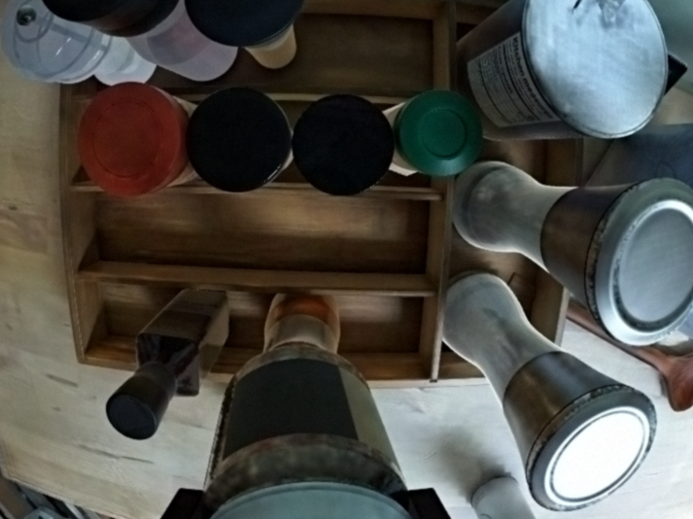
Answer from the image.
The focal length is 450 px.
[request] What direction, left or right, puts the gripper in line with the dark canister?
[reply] right
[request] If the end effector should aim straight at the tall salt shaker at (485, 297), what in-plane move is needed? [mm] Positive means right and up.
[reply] 118, 49
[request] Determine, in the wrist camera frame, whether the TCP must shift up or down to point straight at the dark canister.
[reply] up
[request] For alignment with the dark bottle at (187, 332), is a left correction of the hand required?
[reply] yes
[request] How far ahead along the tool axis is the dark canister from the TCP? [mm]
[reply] 43
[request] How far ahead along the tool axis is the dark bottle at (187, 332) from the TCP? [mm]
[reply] 142
